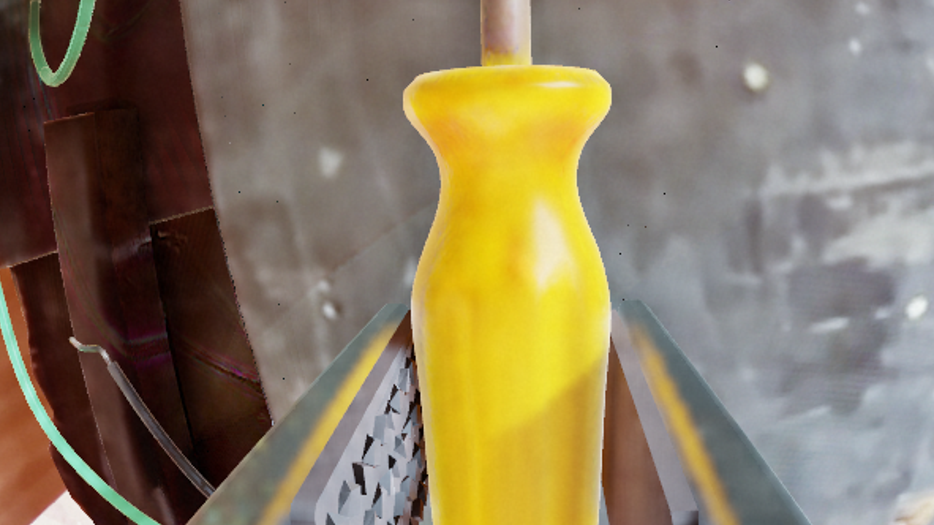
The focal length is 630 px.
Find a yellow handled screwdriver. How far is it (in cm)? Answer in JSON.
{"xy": [517, 185], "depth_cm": 6.7}
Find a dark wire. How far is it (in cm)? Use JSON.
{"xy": [203, 486], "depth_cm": 13.1}
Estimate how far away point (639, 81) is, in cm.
10.8
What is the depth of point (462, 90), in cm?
6.1
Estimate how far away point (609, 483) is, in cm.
7.9
